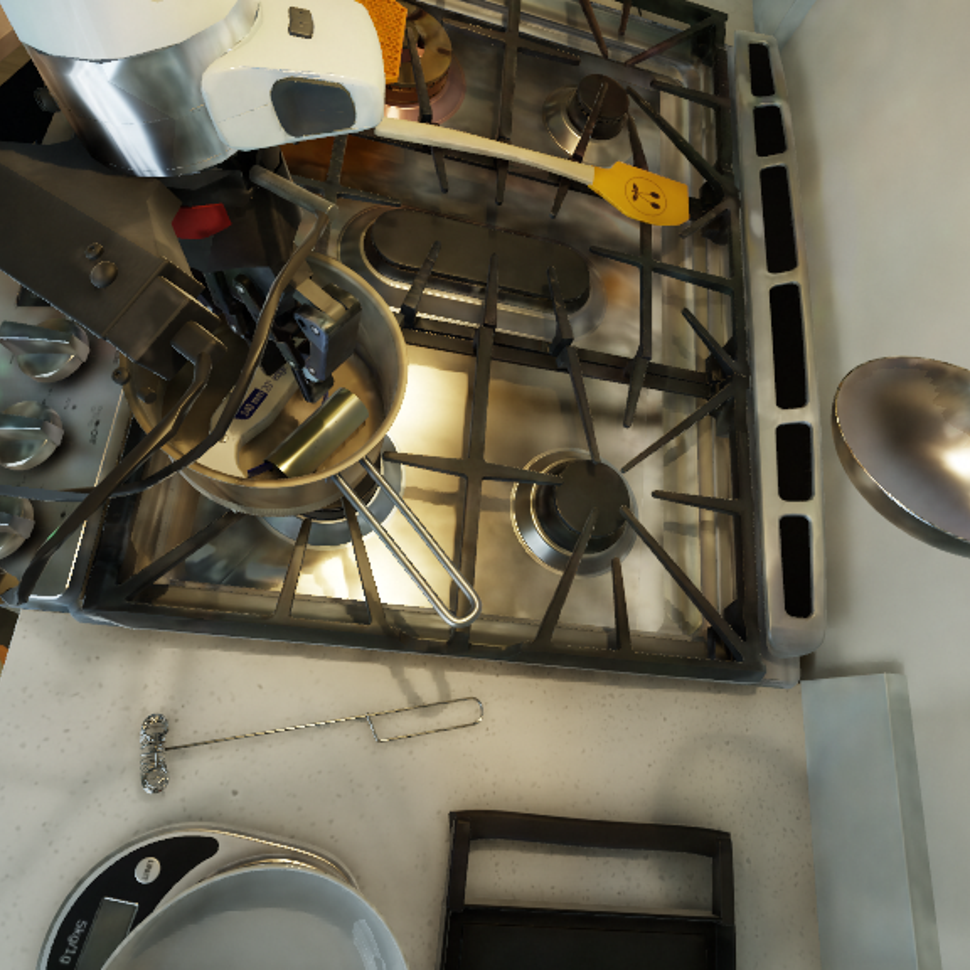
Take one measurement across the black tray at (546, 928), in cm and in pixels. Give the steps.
Physical size ≈ 21.9 cm
Edge pixels: (444, 889), (733, 889)
Apparent size = 733 − 444 = 289 px
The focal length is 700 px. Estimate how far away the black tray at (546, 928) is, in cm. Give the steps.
Depth = focal length × physical size ÷ apparent size = 700 × 21.9 ÷ 289 = 53.0 cm
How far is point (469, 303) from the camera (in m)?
0.696
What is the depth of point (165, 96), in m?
0.257
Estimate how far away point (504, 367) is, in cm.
69.6
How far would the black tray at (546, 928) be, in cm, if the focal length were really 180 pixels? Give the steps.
Depth = focal length × physical size ÷ apparent size = 180 × 21.9 ÷ 289 = 13.6 cm
